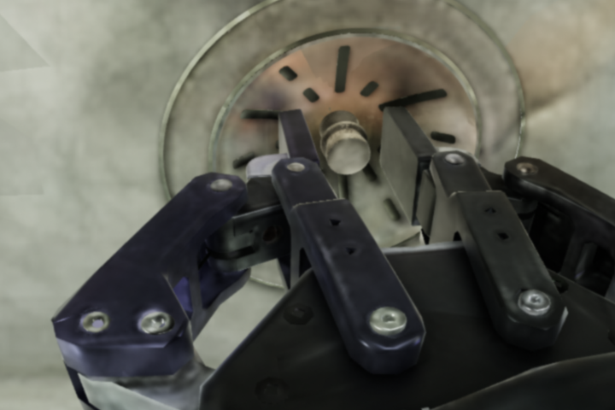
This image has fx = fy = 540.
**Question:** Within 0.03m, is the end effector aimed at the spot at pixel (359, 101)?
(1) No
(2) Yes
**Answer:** 2

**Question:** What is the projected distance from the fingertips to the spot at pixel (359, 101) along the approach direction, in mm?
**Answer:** 5mm.

